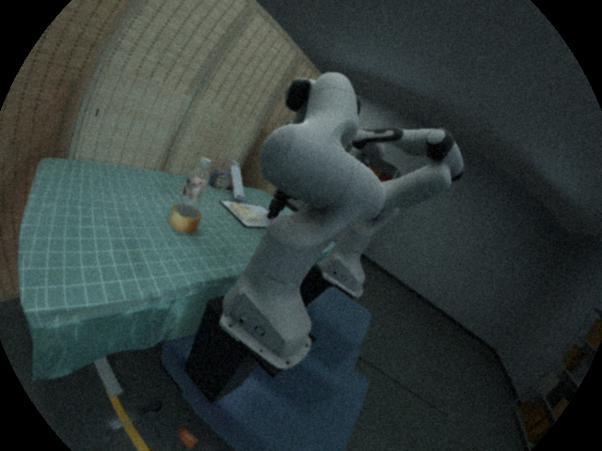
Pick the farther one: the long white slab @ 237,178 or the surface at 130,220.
The long white slab @ 237,178.
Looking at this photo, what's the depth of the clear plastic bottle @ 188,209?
58.5 centimeters.
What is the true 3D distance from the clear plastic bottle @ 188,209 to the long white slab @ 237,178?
60.9 centimeters.
